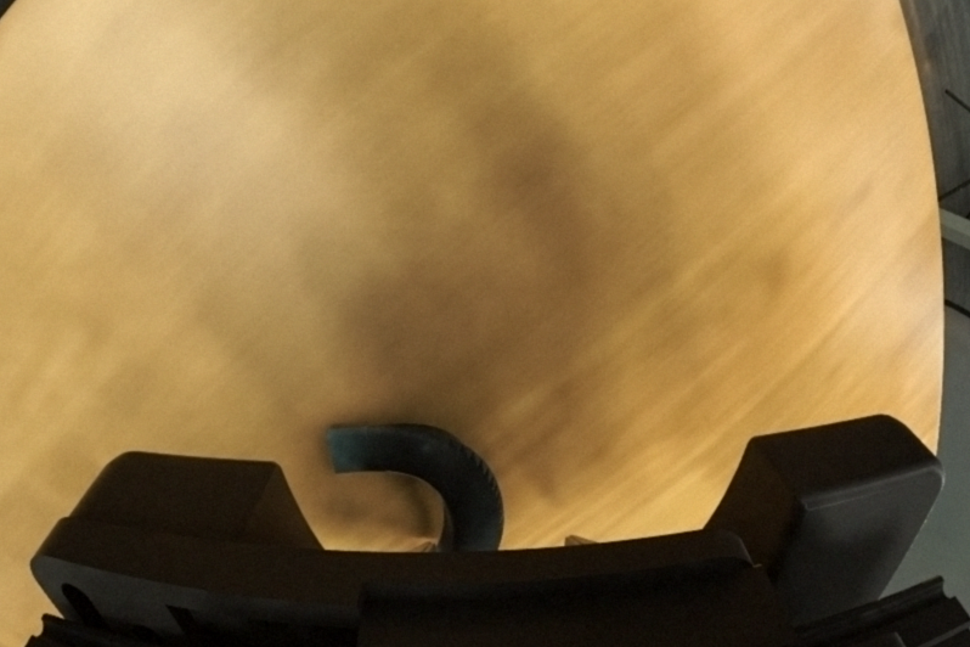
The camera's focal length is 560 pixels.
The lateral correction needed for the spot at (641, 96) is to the right.
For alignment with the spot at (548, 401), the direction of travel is right.
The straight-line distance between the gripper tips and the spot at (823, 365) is 139 millimetres.
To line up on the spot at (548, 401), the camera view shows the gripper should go up.
